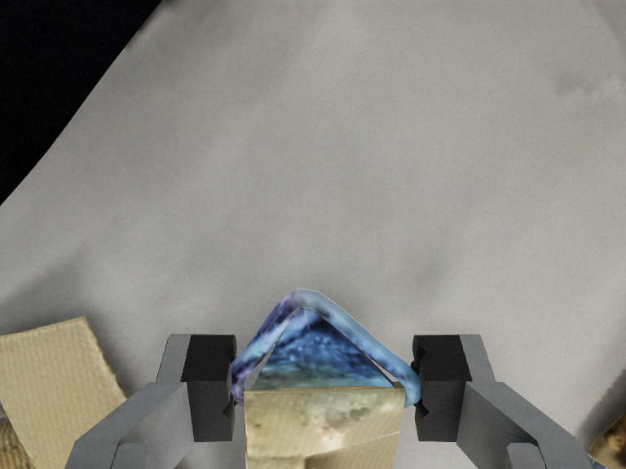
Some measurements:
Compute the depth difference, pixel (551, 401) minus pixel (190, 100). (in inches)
Pixel (551, 401) is more remote from the camera than pixel (190, 100) by 1.0 inches.

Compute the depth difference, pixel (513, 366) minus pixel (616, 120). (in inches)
Pixel (513, 366) is more remote from the camera than pixel (616, 120) by 1.0 inches.

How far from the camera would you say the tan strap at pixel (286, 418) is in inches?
From the viewpoint of this photo, the tan strap at pixel (286, 418) is 5.7 inches away.

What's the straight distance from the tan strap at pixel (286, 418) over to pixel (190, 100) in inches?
The distance from the tan strap at pixel (286, 418) to pixel (190, 100) is 2.9 inches.

